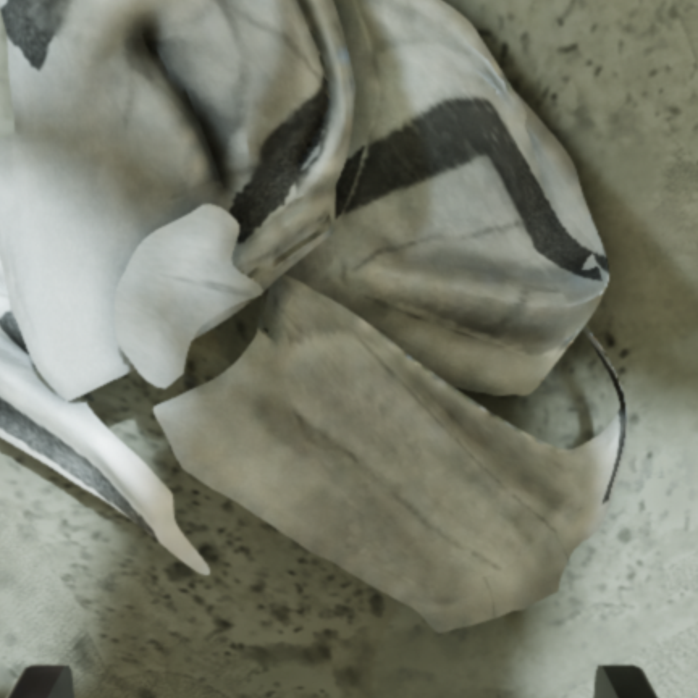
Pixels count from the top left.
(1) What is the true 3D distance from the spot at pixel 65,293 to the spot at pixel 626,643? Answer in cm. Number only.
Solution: 22.7
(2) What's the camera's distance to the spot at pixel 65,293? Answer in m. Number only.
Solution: 0.260
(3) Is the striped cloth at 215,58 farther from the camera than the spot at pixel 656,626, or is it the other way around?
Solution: spot at pixel 656,626
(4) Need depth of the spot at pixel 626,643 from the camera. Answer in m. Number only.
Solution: 0.335
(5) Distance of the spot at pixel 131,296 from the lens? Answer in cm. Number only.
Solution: 24.9
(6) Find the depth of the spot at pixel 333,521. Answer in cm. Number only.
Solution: 26.9
